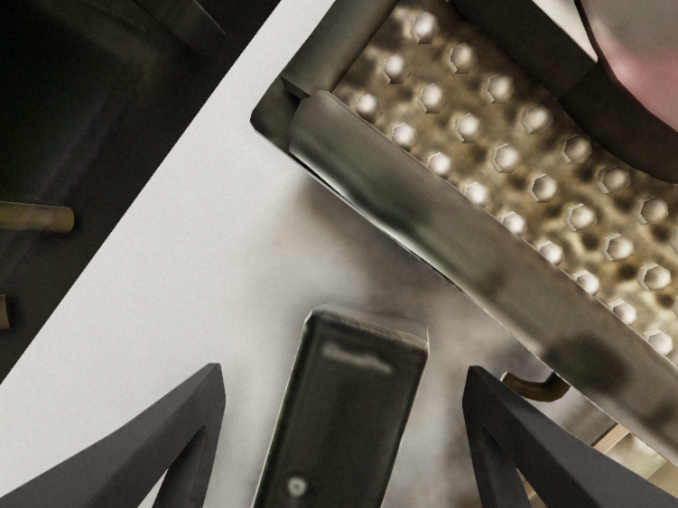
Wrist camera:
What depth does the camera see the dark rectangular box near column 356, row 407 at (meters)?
0.111 meters
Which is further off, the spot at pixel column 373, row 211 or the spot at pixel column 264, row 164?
the spot at pixel column 264, row 164
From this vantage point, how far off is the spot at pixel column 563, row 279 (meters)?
0.065 meters
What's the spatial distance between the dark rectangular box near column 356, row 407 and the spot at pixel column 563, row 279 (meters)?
0.068 meters
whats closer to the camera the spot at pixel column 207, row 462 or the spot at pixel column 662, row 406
the spot at pixel column 662, row 406
